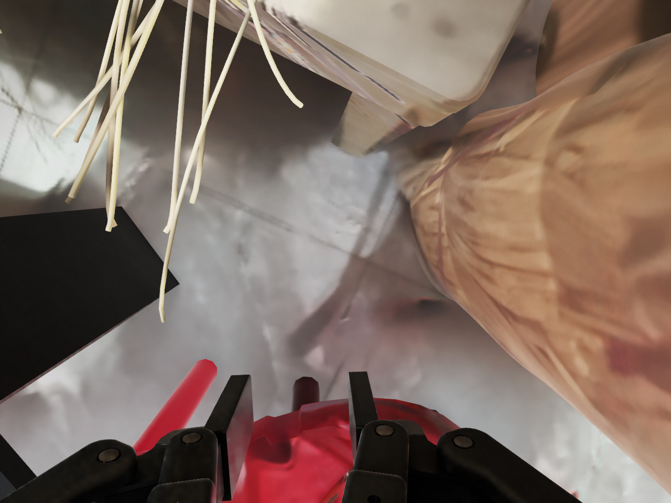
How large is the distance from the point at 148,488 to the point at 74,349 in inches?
12.12

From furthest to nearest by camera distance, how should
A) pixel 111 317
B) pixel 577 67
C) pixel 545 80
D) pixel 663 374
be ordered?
1. pixel 545 80
2. pixel 577 67
3. pixel 111 317
4. pixel 663 374

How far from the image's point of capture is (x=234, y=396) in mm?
136

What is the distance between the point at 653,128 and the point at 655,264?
2.30 inches

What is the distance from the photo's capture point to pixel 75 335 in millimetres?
368

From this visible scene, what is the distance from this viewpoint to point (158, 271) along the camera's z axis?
57.1 cm

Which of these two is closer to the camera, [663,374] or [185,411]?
[663,374]

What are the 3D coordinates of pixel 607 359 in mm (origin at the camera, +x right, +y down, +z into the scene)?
(122, 48, 196)

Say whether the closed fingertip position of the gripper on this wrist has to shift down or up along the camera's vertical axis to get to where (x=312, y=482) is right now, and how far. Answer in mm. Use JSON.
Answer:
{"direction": "down", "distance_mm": 202}

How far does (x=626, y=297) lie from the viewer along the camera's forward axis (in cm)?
18.0

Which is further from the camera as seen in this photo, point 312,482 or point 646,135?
point 312,482

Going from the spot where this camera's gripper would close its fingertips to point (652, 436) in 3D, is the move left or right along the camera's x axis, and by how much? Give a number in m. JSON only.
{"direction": "right", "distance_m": 0.141}

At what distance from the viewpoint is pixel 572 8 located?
0.49 m

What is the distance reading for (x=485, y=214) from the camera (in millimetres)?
330

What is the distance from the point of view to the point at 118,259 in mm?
501

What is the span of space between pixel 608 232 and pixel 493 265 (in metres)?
0.13

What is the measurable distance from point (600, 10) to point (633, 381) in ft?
1.28

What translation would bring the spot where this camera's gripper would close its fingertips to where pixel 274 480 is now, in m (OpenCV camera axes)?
(-0.054, 0.198, 0.321)

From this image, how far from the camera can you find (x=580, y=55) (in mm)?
468

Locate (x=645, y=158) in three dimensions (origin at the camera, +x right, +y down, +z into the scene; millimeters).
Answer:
(126, -38, 176)

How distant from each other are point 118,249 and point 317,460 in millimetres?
333

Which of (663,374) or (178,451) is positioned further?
(663,374)

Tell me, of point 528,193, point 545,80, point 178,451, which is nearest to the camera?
point 178,451

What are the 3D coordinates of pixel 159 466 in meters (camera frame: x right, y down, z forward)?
(-0.043, 0.053, 0.107)

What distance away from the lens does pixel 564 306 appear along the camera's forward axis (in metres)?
0.23

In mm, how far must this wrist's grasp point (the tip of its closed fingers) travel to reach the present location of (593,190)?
162

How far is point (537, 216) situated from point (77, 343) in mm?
363
